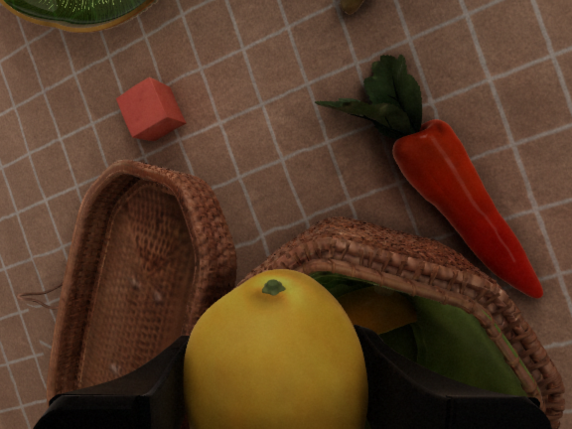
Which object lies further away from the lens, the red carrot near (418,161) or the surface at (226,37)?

The surface at (226,37), I'd say.

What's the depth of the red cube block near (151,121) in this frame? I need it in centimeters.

Estimated at 31.0 cm.

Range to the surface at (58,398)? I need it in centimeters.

About 8.7 cm from the camera.

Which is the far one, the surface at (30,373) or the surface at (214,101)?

The surface at (30,373).

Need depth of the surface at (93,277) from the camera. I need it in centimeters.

Roughly 35.9 cm.

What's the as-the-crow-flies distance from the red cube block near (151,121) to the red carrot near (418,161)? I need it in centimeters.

That's roughly 19.9 cm.

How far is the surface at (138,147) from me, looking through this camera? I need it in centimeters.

I'd estimate 35.2 cm.

